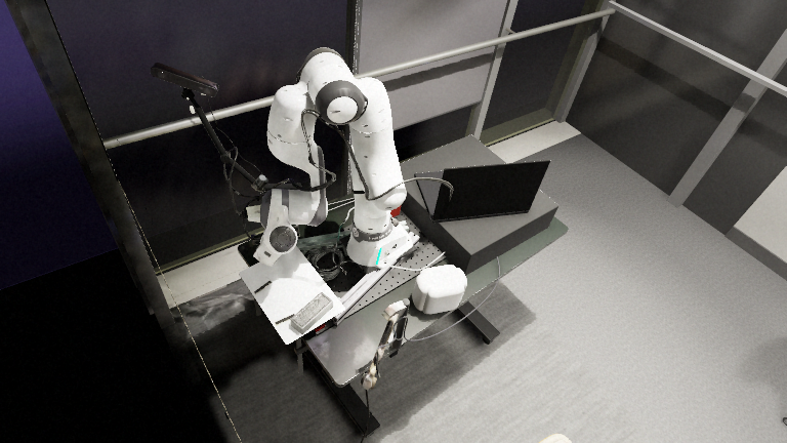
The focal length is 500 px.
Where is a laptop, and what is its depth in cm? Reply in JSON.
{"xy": [475, 193], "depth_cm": 160.2}
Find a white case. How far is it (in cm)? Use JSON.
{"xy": [429, 288], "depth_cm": 147.3}
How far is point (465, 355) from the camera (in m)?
2.312
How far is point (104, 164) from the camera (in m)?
1.575
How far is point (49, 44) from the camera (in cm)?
127.8
